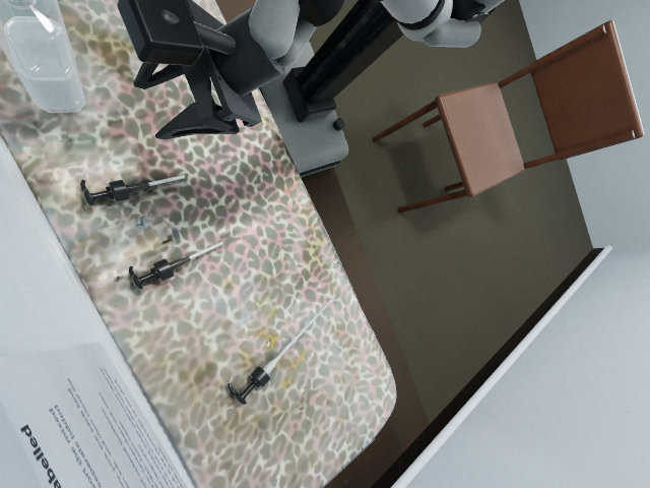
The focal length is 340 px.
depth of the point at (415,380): 1.62m.
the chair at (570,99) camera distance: 1.27m.
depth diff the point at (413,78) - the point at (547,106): 0.48m.
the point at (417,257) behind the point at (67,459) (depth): 1.54m.
